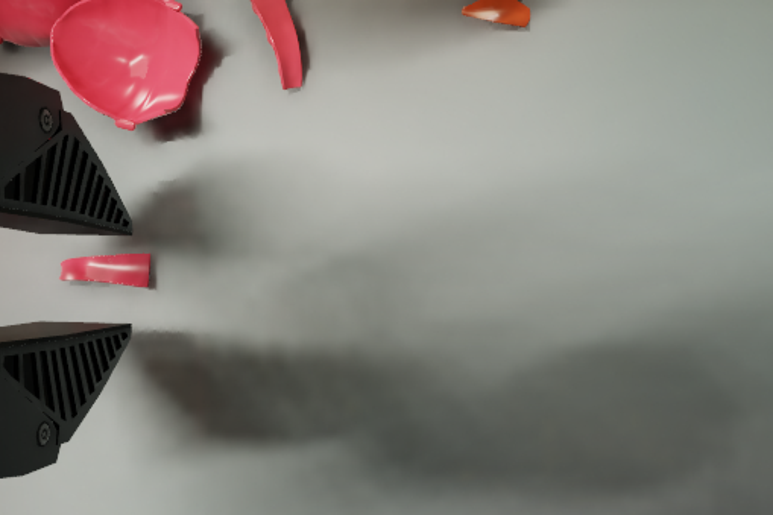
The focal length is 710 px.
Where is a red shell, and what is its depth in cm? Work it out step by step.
Pixel: (137, 53)
Edges: (54, 65), (198, 65)
Apparent span = 198 - 54 = 144 px
True span ≈ 4.3 cm
Depth = focal length * true span / apparent span = 710 * 4.3 / 144 = 21.2 cm
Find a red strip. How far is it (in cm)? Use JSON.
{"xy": [137, 263], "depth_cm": 22.1}
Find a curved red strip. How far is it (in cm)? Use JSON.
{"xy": [281, 35], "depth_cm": 20.5}
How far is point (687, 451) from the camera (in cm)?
19.0
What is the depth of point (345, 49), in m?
0.208
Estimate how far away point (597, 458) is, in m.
0.195
